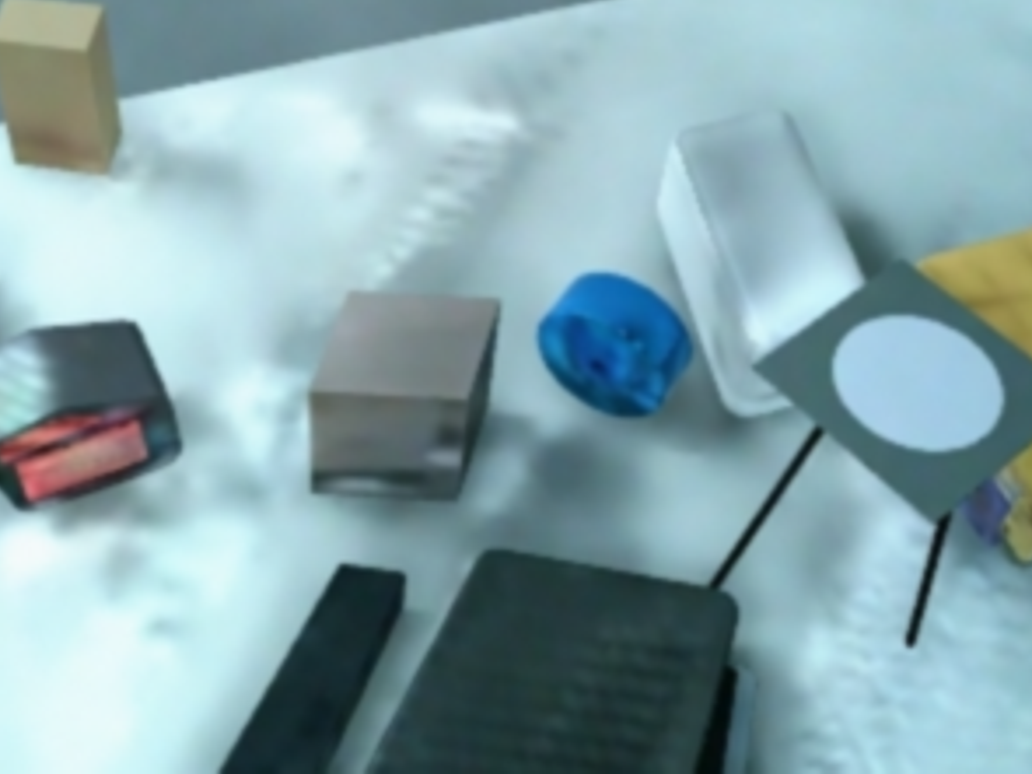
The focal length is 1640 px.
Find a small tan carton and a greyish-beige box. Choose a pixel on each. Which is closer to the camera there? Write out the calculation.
Small tan carton: pixel (43, 71), depth ~ 98.8 cm
Greyish-beige box: pixel (435, 365), depth ~ 83.3 cm
Depths: 83.3 < 98.8
Closer: greyish-beige box
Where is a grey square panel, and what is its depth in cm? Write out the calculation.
Pixel: (935, 369)
Edge pixels: (830, 308), (1009, 461)
Span in the image = sqrt((1009 - 830)**2 + (461 - 308)**2) = 235 px
Actual span ~ 11.1 cm
Distance = focal length * actual span / span in the image = 1640 * 11.1 / 235 = 77.5 cm
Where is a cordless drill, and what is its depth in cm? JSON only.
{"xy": [110, 387], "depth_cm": 85.5}
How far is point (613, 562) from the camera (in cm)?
87.4
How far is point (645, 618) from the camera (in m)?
0.806
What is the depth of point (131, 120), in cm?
108.4
